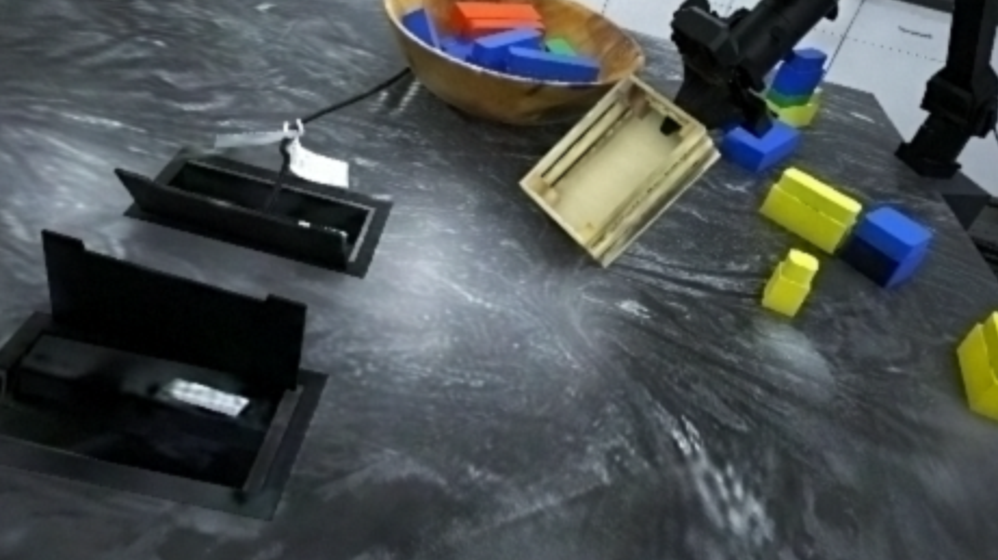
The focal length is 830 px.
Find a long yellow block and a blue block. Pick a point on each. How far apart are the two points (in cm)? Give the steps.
Long yellow block: at (799, 191), depth ≈ 96.2 cm
Blue block: at (897, 254), depth ≈ 90.1 cm
Difference across the image ≈ 10.8 cm
Depth difference = 96.2 − 90.1 = 6.1 cm
Distance = √(difference across the image² + depth difference²) = √(10.8² + 6.1²) = 12.4 cm
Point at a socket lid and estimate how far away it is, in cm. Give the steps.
Pixel: (143, 314)
Edges: (47, 275), (301, 348)
Size in pixels = √((301 − 47)² + (348 − 275)²) = 264 px
Real size ≈ 19.1 cm
Depth = focal length × real size / size in pixels = 830 × 19.1 / 264 = 60.0 cm
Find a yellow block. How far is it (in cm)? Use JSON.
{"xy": [992, 357], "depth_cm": 77.8}
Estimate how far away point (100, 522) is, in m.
0.51
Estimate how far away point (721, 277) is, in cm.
86.9
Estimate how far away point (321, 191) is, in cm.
84.0
